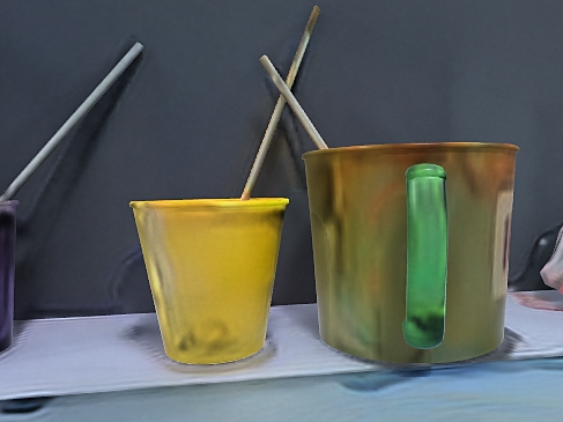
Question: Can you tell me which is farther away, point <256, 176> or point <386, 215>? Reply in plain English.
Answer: point <256, 176>

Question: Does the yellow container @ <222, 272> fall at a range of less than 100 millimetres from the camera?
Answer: no

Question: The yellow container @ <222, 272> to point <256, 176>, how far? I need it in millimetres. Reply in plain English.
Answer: 68 millimetres or so.

